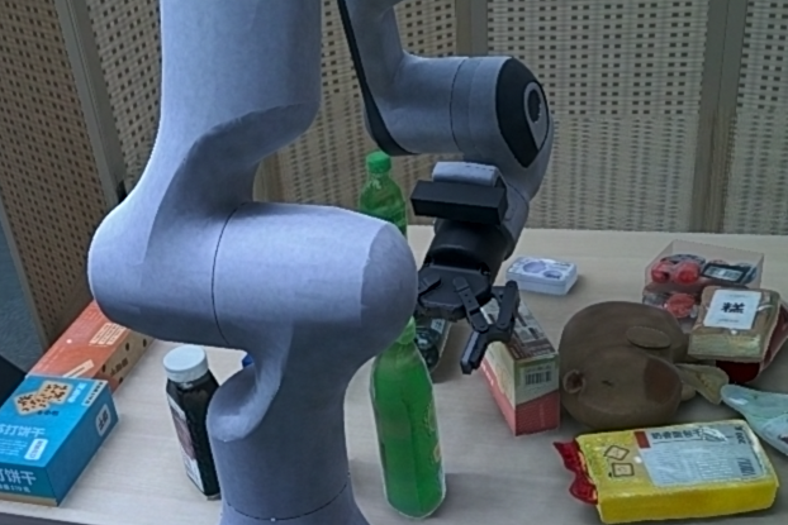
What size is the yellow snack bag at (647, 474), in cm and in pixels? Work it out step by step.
True size ≈ 18.2 cm
Edges: (571, 483), (770, 462)
Size in the image = √((770 − 571)² + (483 − 462)²) = 200 px
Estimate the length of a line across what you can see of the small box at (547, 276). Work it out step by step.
True size ≈ 9.0 cm
Edges: (505, 271), (576, 280)
Size in the image = √((576 − 505)² + (280 − 271)²) = 72 px
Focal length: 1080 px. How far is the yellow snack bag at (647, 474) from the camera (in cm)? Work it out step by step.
Distance from the camera = focal length × true size / size in the image = 1080 × 18.2 / 200 = 98.3 cm
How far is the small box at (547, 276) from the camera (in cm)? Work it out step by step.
Distance from the camera = focal length × true size / size in the image = 1080 × 9.0 / 72 = 135.0 cm
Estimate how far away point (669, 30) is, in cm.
205.6
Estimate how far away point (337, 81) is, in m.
2.157
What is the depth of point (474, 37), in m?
2.188
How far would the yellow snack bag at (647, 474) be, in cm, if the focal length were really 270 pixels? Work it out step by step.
Distance from the camera = focal length × true size / size in the image = 270 × 18.2 / 200 = 24.6 cm
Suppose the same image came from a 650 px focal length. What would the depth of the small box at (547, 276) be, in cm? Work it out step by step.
Distance from the camera = focal length × true size / size in the image = 650 × 9.0 / 72 = 81.2 cm
